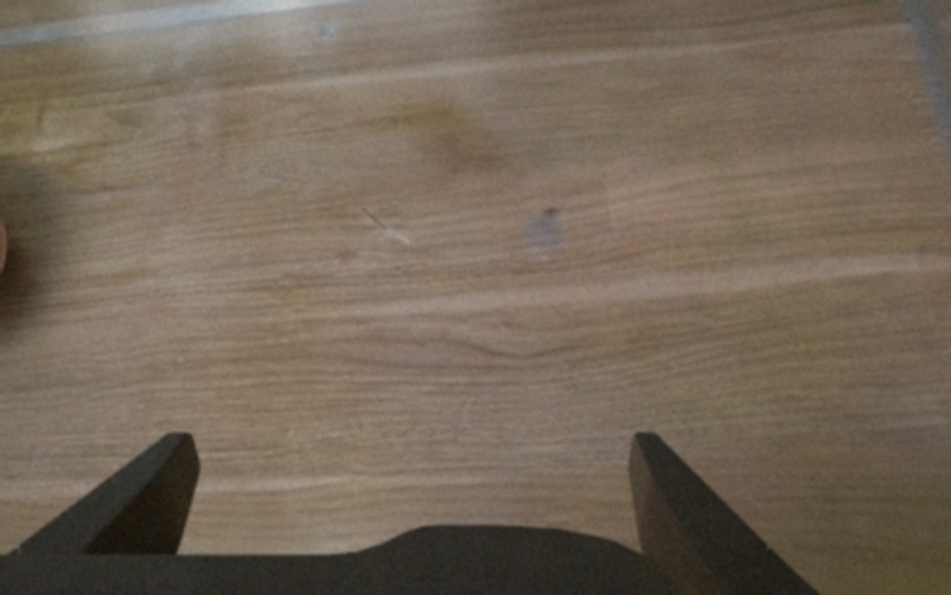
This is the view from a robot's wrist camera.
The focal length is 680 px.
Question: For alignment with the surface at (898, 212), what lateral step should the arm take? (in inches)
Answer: 10.8 in right.

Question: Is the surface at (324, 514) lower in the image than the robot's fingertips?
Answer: Yes.

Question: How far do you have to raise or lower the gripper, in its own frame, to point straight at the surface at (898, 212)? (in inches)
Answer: 3.0 in down.

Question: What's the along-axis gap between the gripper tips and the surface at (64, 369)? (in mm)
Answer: Around 261 mm.

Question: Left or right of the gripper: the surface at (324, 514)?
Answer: Left.

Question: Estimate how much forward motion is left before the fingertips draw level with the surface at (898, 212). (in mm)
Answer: Around 286 mm.

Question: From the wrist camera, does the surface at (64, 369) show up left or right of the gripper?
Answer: Left.

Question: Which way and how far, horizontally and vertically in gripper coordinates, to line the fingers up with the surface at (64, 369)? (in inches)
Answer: 10.2 in left / 7.0 in down.

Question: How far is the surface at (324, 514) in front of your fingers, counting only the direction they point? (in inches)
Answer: Around 7.0 in.

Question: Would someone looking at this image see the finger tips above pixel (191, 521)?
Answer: Yes.

